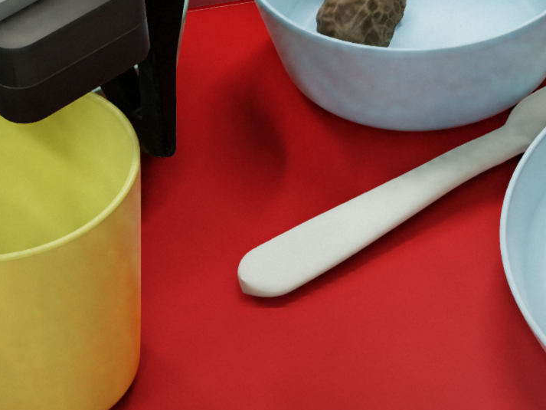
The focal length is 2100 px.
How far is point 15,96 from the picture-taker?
48.8 cm

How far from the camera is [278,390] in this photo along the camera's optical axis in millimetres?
628

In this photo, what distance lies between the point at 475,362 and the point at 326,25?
15.7 cm

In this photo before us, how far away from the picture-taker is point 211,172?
70.4 cm

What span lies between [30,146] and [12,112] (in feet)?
0.438

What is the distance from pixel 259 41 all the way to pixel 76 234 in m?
0.211

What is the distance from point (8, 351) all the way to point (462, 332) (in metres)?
0.142

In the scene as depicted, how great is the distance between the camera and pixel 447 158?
68.1cm

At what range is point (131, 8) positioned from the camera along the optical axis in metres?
0.496

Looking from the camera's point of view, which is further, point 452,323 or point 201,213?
point 201,213

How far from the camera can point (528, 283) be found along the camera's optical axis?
0.643 meters

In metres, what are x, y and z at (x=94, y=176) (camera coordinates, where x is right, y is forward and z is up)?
(-0.053, 0.622, 0.008)

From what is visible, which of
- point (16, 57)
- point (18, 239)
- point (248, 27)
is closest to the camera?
point (16, 57)

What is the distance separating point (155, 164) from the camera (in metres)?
0.710

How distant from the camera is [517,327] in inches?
25.18

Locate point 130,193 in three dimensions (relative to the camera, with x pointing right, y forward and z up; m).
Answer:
(-0.039, 0.575, 0.003)

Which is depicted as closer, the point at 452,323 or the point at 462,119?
the point at 452,323

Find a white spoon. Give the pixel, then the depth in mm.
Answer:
(299, 260), 659 mm
